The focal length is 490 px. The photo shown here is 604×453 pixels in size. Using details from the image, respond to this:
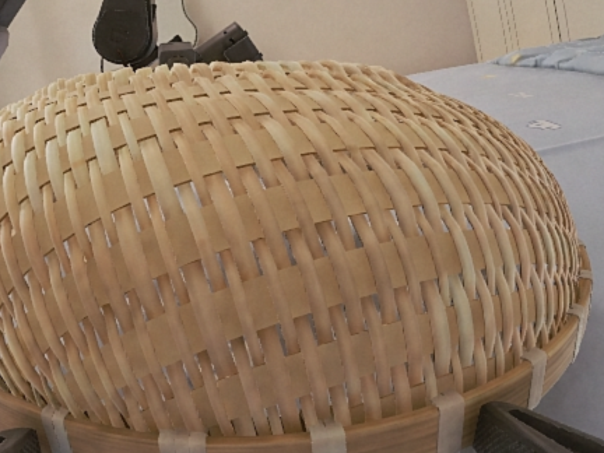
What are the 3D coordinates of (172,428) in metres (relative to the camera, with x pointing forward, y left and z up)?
(0.083, 0.023, -0.038)

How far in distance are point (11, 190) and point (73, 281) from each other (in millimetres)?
27

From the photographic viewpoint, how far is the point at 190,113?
9.9 cm

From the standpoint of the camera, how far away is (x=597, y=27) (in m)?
1.341

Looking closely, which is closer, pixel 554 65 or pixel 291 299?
pixel 291 299

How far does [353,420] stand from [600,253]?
0.202m

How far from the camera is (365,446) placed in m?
0.086

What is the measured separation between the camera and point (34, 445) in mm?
84

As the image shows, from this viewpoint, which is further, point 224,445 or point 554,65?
point 554,65

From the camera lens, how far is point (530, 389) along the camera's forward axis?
0.102 metres

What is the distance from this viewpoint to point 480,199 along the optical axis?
0.332 feet

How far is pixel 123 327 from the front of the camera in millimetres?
81

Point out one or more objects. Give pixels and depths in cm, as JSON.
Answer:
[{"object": "woven basket", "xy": [37, 140], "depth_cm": 9.8}]

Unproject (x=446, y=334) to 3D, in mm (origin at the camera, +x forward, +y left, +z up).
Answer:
(91, -28, -21)

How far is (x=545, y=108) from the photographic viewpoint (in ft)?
1.862

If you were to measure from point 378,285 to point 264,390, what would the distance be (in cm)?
2.7

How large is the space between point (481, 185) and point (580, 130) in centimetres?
42.6
